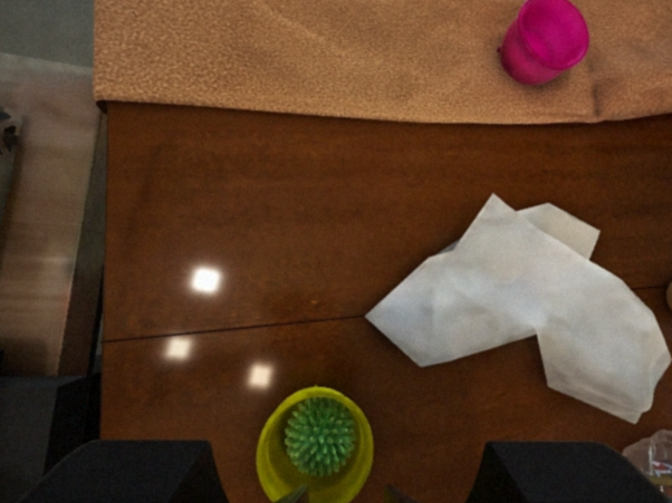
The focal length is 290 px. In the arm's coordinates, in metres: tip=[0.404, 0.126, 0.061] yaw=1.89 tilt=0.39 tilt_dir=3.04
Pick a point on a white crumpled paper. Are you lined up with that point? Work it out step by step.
White crumpled paper: pixel (499, 251)
Spot straight below the gripper: (337, 458)
Offset right in the picture: about 0.113 m
Offset up in the picture: about 0.120 m
Picture right, in the arm's axes = (cos(yaw), sin(yaw)) = (cos(1.89), sin(1.89)) = (-0.314, 0.949)
Picture up, in the arm's axes = (-sin(yaw), cos(yaw)) = (-0.949, -0.314)
Move = offset right * picture right + offset up * picture up = 0.113 * (-0.314, 0.949) + 0.120 * (-0.949, -0.314) = (-0.149, 0.070) m
Target = tip + move = (0.404, 0.126) + (-0.149, 0.070) = (0.255, 0.196) m
Distance to move = sqrt((-0.149)^2 + 0.070^2) = 0.165 m
Lined up (within 0.02 m)? 0.165 >= 0.02, so no
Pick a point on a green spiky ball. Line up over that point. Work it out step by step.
Green spiky ball: pixel (323, 438)
Spot straight below the gripper: (337, 458)
Offset right in the picture: about -0.010 m
Offset up in the picture: about 0.016 m
Picture right, in the arm's axes = (cos(yaw), sin(yaw)) = (cos(1.89), sin(1.89)) = (-0.314, 0.949)
Picture up, in the arm's axes = (-sin(yaw), cos(yaw)) = (-0.949, -0.314)
Move = offset right * picture right + offset up * picture up = -0.010 * (-0.314, 0.949) + 0.016 * (-0.949, -0.314) = (-0.012, -0.015) m
Target = tip + move = (0.404, 0.126) + (-0.012, -0.015) = (0.392, 0.111) m
Distance to move = sqrt((-0.012)^2 + (-0.015)^2) = 0.019 m
Lined up to begin with (within 0.02 m)? 0.019 < 0.02, so yes
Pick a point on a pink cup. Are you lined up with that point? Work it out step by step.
Pink cup: pixel (547, 44)
Spot straight below the gripper: (337, 458)
Offset right in the picture: about 0.174 m
Offset up in the picture: about 0.296 m
Picture right, in the arm's axes = (cos(yaw), sin(yaw)) = (cos(1.89), sin(1.89)) = (-0.314, 0.949)
Picture up, in the arm's axes = (-sin(yaw), cos(yaw)) = (-0.949, -0.314)
Move = offset right * picture right + offset up * picture up = 0.174 * (-0.314, 0.949) + 0.296 * (-0.949, -0.314) = (-0.336, 0.072) m
Target = tip + move = (0.404, 0.126) + (-0.336, 0.072) = (0.068, 0.198) m
Distance to move = sqrt((-0.336)^2 + 0.072^2) = 0.344 m
Lined up (within 0.02 m)? 0.344 >= 0.02, so no
